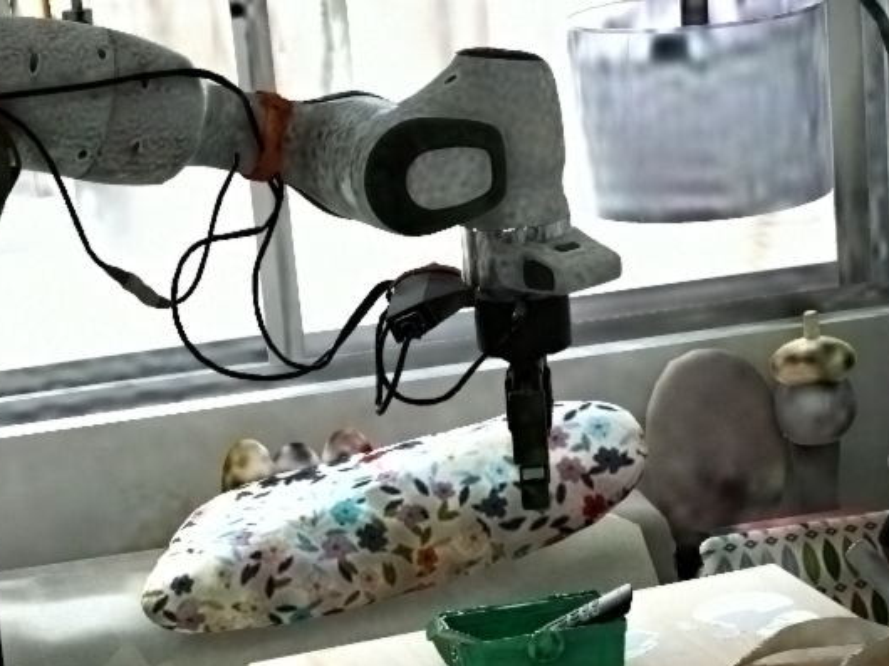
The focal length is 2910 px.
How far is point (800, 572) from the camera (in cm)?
334.2
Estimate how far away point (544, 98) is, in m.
2.188
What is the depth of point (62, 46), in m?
2.025
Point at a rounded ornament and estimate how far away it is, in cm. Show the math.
Pixel: (809, 366)
Edge pixels: (776, 416), (856, 407)
Apparent size = √((856 - 776)² + (416 - 407)²) = 81 px
Real size ≈ 11.2 cm
Distance = focal length · real size / apparent size = 2910 · 11.2 / 81 = 402.4 cm
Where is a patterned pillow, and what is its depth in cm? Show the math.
Pixel: (331, 567)
Edge pixels: (144, 586), (647, 454)
Apparent size = √((647 - 144)² + (586 - 454)²) = 520 px
Real size ≈ 67.7 cm
Distance = focal length · real size / apparent size = 2910 · 67.7 / 520 = 378.9 cm
